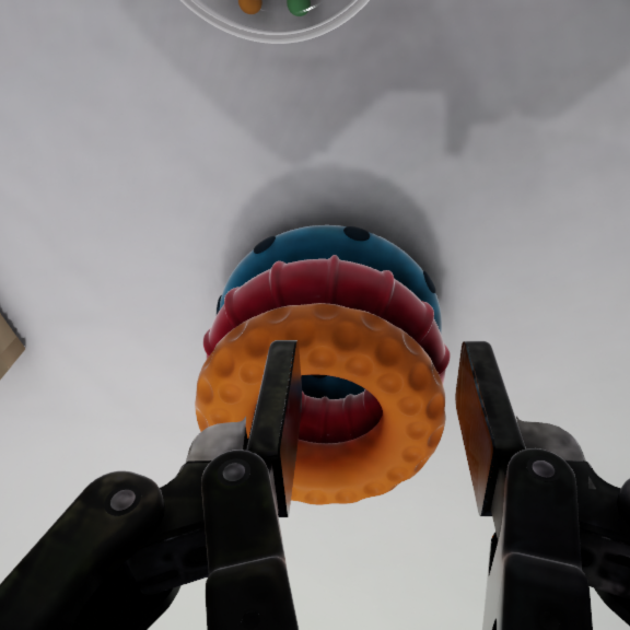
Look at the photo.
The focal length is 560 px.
200 mm forward along the gripper axis — would that still leave it short of the point at [376, 223]?
=> No.
